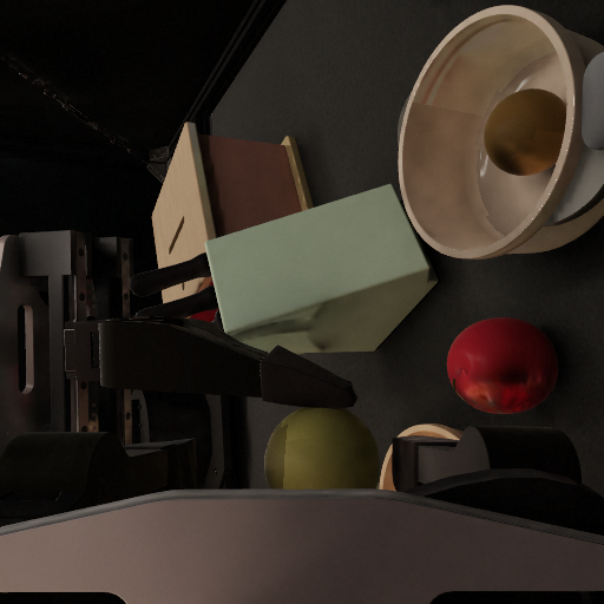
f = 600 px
Under 58 centimetres from the camera, the golden-brown round toy at (524, 116)? Answer: Yes.
Compare the depth of the knife at (186, 269) and the red round toy at (514, 374). Which is farther? Answer: The knife.
Let me know how far beyond pixel (499, 598) pixel (399, 127) sits along the viewing direction. No need to be exact. Answer: 26 centimetres.
